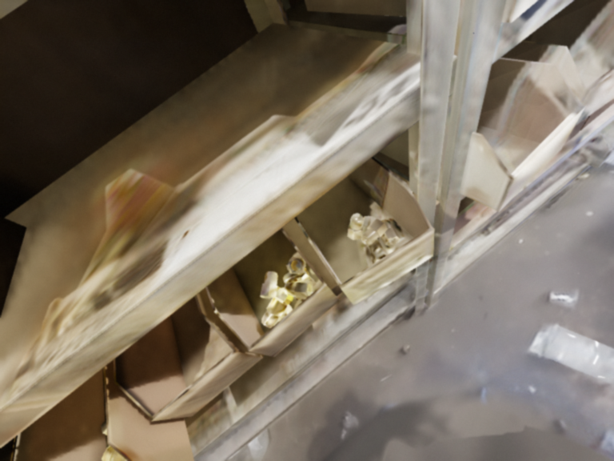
> Is the gold fittings at x=301, y=278 in front of the plastic wrapper at x=556, y=348, as seen from the camera?
Options: Yes | No
Yes
> How far apart, point to point, are the point at x=262, y=305 and the gold fittings at x=301, y=278?
Options: 8.0 centimetres | 5.6 centimetres
8.0 centimetres
> What's the depth to the point at x=360, y=198?
Options: 41.9 centimetres | 83.8 centimetres
41.9 centimetres
